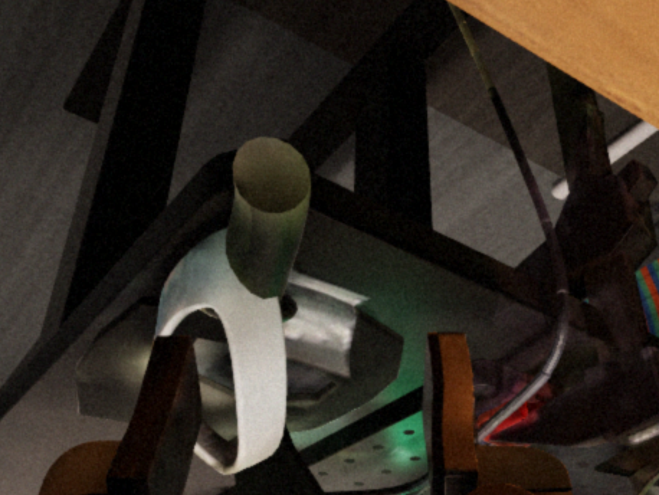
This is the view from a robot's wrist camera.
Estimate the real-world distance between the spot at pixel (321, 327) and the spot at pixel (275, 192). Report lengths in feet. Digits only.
0.3

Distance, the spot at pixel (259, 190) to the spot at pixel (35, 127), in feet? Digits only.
4.4

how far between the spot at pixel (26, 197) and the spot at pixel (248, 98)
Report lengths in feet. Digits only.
1.8

